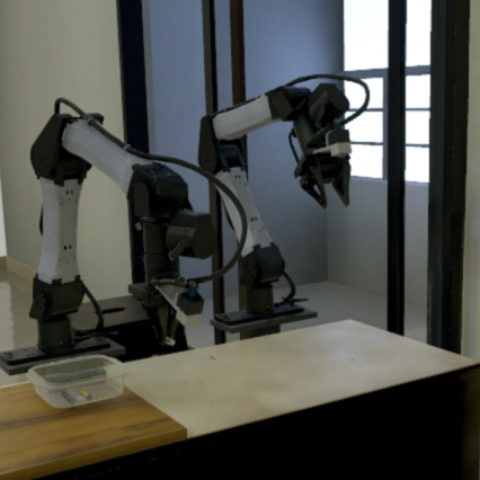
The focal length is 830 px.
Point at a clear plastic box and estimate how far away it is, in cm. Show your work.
Location: (61, 391)
Endpoints: (35, 389), (128, 371)
Size in pixels = √((128 - 35)² + (389 - 371)²) = 95 px
True size ≈ 14.9 cm
Distance from the camera = focal length · true size / size in pixels = 830 · 14.9 / 95 = 130.2 cm
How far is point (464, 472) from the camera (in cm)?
155.0
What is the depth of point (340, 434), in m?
1.36
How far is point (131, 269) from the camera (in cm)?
331.6
